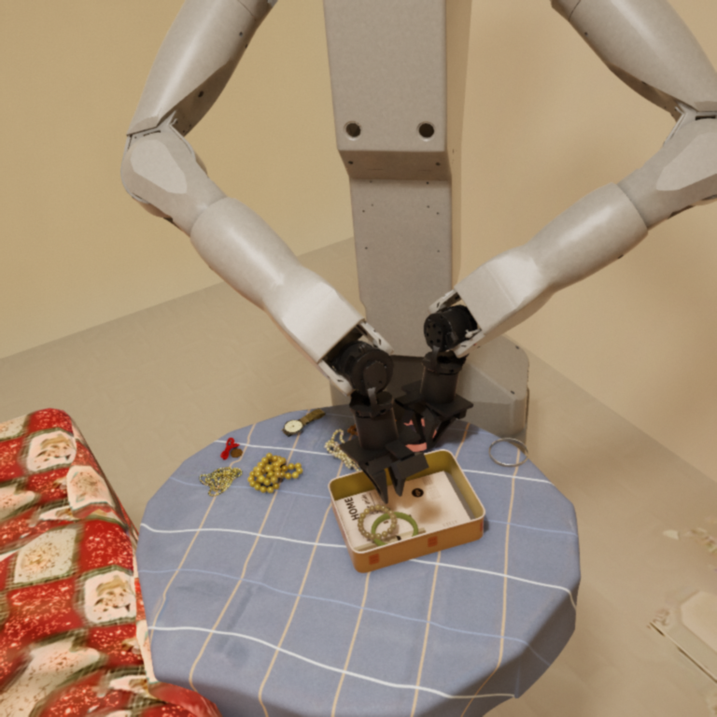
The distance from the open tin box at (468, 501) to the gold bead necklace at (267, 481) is 322 mm.
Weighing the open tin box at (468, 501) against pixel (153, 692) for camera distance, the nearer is pixel (153, 692).
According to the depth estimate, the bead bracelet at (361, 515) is 1186 mm from the camera.
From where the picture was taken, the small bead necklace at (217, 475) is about 1288 mm away.
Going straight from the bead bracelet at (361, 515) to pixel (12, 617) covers 514 mm.
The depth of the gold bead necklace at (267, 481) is 1252 mm.
